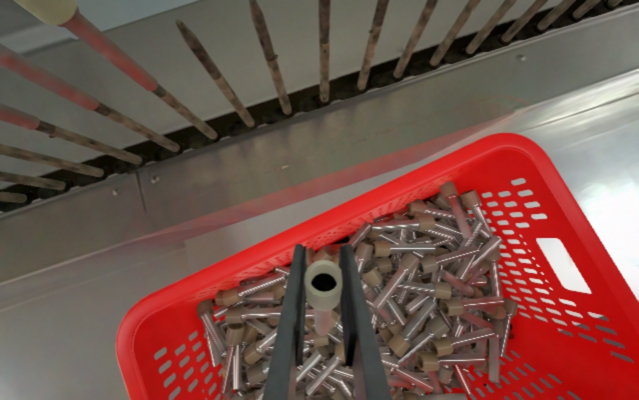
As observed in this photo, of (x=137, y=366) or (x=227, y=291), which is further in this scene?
(x=227, y=291)

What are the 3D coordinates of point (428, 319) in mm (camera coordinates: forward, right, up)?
(321, 157, -171)

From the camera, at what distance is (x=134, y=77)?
169 mm

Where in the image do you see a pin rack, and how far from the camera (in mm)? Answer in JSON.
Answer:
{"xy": [454, 56], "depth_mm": 299}

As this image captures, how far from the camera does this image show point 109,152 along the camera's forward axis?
24.7 cm

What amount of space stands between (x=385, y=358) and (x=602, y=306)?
9.96 inches

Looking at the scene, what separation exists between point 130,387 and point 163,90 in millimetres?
303

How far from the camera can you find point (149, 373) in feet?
0.808

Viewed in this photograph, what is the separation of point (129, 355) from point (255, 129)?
11.45 inches

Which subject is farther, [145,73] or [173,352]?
[173,352]

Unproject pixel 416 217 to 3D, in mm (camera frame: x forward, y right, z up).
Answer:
(324, 141, -25)

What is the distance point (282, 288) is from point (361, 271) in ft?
0.388

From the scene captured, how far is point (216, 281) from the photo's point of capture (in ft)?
0.815

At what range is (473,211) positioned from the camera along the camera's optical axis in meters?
0.339

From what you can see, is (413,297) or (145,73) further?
(413,297)

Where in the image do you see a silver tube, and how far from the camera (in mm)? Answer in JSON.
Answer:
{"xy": [317, 281], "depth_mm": 130}

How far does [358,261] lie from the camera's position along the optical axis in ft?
1.038

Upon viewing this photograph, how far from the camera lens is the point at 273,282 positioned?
0.317m

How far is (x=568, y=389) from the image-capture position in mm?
283
